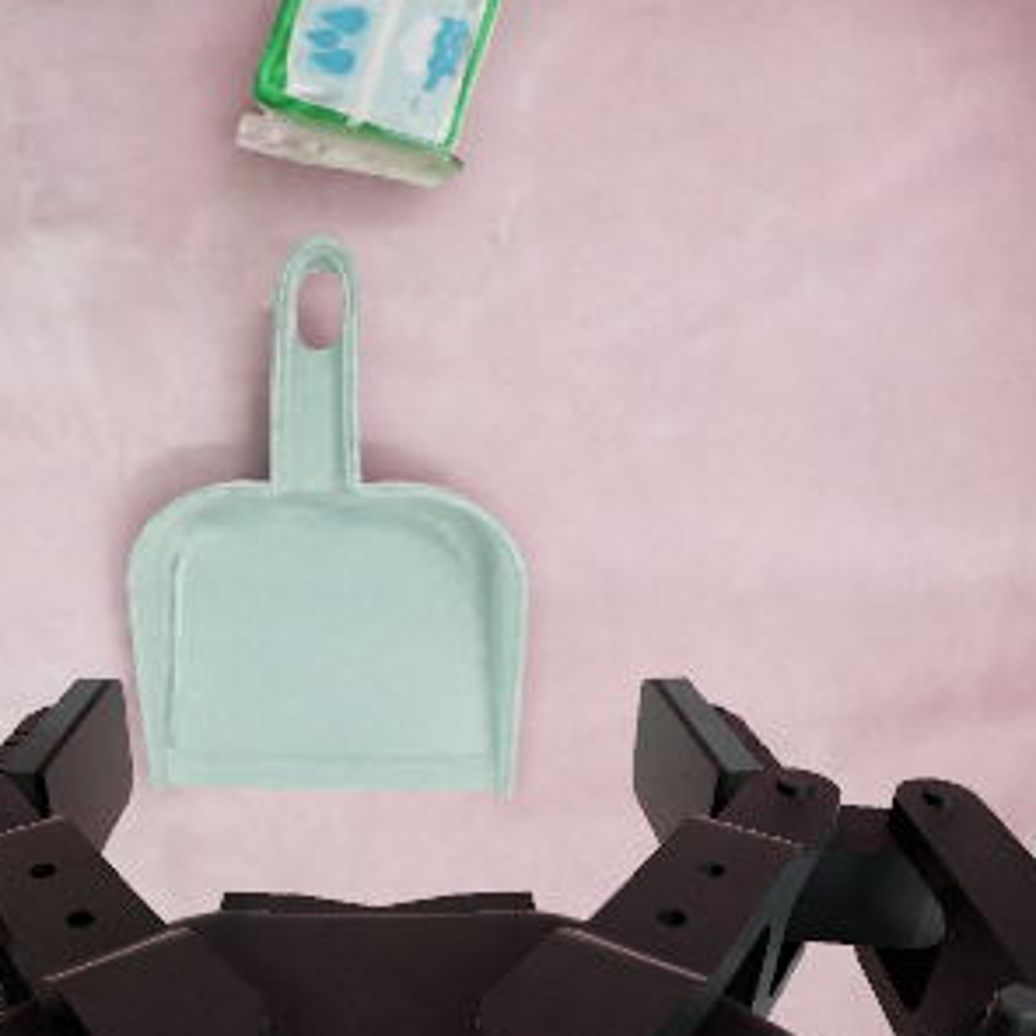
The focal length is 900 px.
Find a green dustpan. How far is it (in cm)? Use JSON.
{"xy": [264, 596], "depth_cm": 32.8}
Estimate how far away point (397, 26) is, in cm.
23.9
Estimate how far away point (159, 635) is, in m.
0.32
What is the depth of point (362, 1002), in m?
0.07
